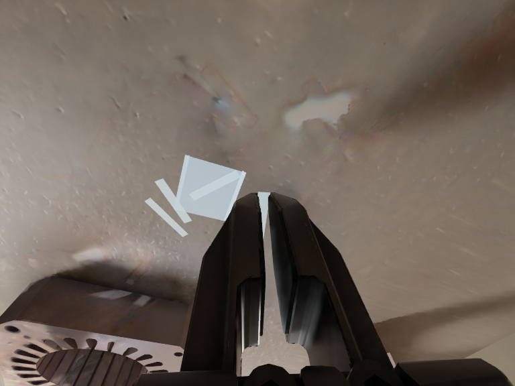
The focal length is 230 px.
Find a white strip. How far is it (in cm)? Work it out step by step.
Position in the image: (158, 210)
Edges: (147, 199), (185, 235)
Apparent size = √((185 - 147)² + (235 - 199)²) = 52 px
Actual size ≈ 3.3 cm
Distance from the camera = focal length · actual size / apparent size = 230 · 3.3 / 52 = 14.6 cm
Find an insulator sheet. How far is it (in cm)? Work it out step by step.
Position in the image: (211, 200)
Edges: (179, 181), (236, 198)
Apparent size = √((236 - 179)² + (198 - 181)²) = 59 px
Actual size ≈ 3.2 cm
Distance from the camera = focal length · actual size / apparent size = 230 · 3.2 / 59 = 12.5 cm
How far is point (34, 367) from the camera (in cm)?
17.4
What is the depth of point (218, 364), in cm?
4.1
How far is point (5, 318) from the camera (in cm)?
14.5
